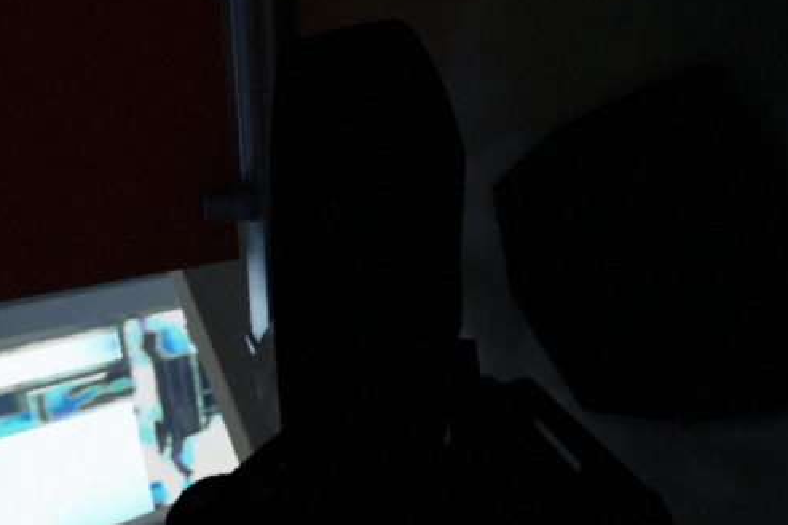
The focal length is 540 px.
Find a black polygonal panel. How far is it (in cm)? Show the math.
Position in the image: (699, 264)
Endpoints: (591, 111), (730, 417)
Apparent size = √((730 − 591)² + (417 − 111)²) = 336 px
Actual size ≈ 17.4 cm
Distance from the camera = focal length × actual size ÷ apparent size = 540 × 17.4 ÷ 336 = 28.0 cm
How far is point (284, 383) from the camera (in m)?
0.181
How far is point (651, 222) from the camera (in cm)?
28.0
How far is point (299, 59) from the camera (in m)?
0.151
